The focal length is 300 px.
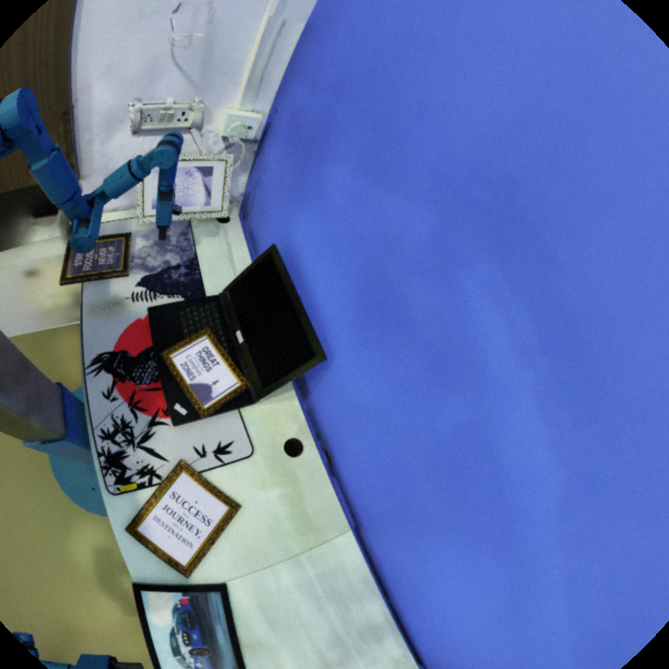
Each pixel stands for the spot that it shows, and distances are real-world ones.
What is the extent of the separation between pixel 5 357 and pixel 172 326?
0.491 metres

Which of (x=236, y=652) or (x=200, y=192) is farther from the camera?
(x=200, y=192)

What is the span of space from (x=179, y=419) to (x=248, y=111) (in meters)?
0.945

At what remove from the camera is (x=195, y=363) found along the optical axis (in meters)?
0.733

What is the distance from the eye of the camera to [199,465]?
642 mm

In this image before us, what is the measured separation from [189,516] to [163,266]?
0.734 metres

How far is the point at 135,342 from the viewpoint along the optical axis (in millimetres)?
707

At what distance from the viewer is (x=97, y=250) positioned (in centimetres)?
75.4

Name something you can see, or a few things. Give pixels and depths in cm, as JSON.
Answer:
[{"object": "printed desk mat", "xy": [112, 338], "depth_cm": 68.0}, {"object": "white socket box", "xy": [250, 115], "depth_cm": 75.8}, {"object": "white switch board", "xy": [153, 125], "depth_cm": 65.9}, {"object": "black laptop", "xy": [254, 338], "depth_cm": 77.4}]

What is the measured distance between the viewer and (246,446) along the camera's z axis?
0.714 meters

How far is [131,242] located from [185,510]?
32.99 inches

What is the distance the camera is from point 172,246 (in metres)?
0.893

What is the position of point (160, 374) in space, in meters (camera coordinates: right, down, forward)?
(-0.446, 0.102, 0.686)

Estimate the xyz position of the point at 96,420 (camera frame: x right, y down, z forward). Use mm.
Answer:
(-592, 213, 571)

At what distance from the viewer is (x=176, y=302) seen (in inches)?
31.26

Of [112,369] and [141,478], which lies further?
[112,369]

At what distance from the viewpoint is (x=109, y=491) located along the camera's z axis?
1.668 feet

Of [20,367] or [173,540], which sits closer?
[20,367]
